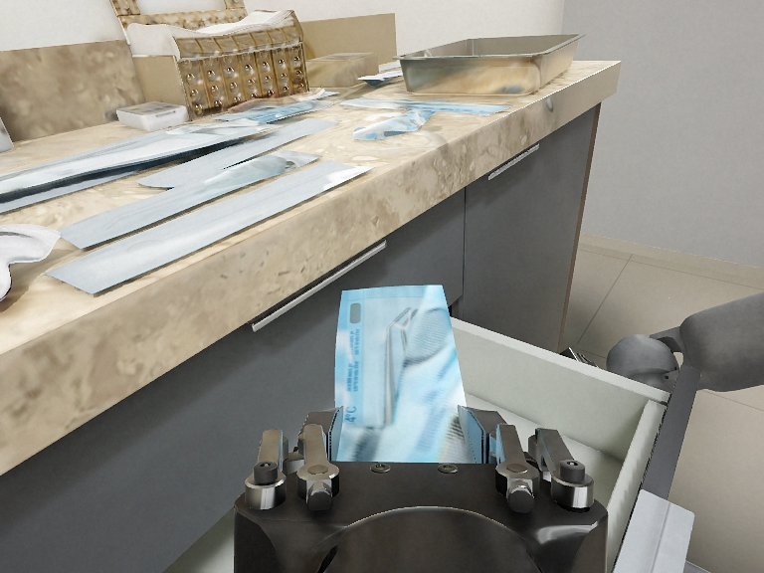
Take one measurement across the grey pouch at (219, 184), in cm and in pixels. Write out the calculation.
Actual size ≈ 20.7 cm
Edge pixels: (66, 239), (309, 153)
Size in pixels = √((309 − 66)² + (239 − 153)²) = 258 px
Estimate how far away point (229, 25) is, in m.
0.69
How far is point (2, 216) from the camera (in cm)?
34.6
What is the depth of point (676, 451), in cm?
38.0
